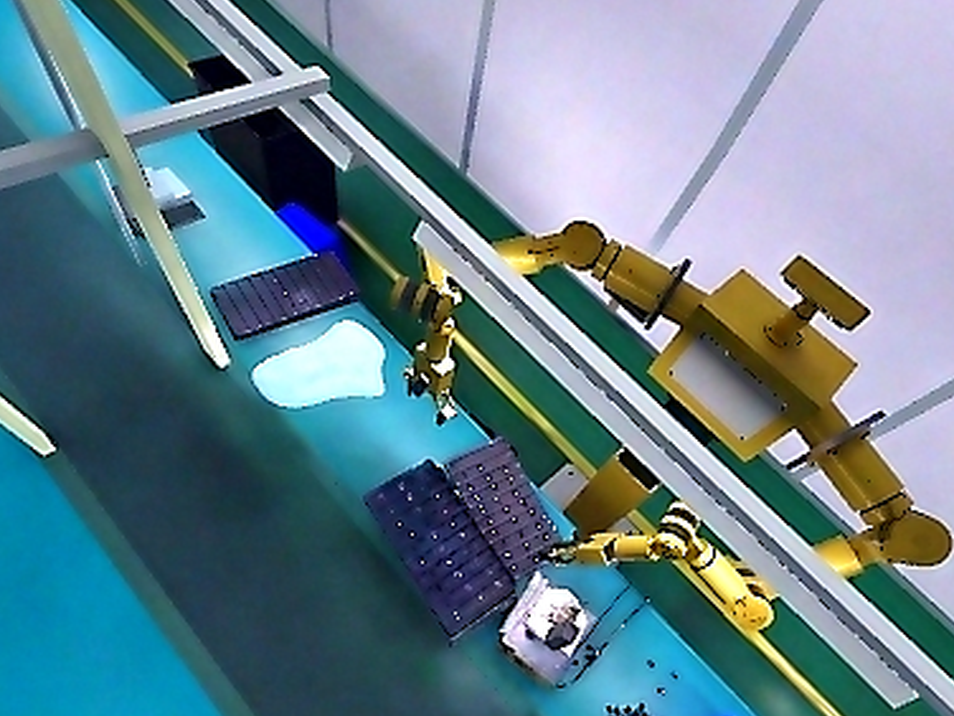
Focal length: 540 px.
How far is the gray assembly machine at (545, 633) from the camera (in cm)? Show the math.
Real size ~ 21.0 cm
Edge pixels: (522, 671), (571, 594)
Size in pixels = sqrt((571 - 522)**2 + (671 - 594)**2) = 91 px
Depth = focal length * real size / size in pixels = 540 * 21.0 / 91 = 124.6 cm
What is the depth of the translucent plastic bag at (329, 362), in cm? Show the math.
Real size ~ 35.7 cm
Edge pixels: (251, 374), (385, 355)
Size in pixels = sqrt((385 - 251)**2 + (374 - 355)**2) = 135 px
Depth = focal length * real size / size in pixels = 540 * 35.7 / 135 = 142.8 cm
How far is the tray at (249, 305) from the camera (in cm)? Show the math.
Real size ~ 37.1 cm
Edge pixels: (223, 313), (347, 272)
Size in pixels = sqrt((347 - 223)**2 + (313 - 272)**2) = 131 px
Depth = focal length * real size / size in pixels = 540 * 37.1 / 131 = 152.9 cm
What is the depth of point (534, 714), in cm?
123.1
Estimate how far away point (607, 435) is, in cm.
252.3
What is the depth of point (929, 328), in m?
1.848
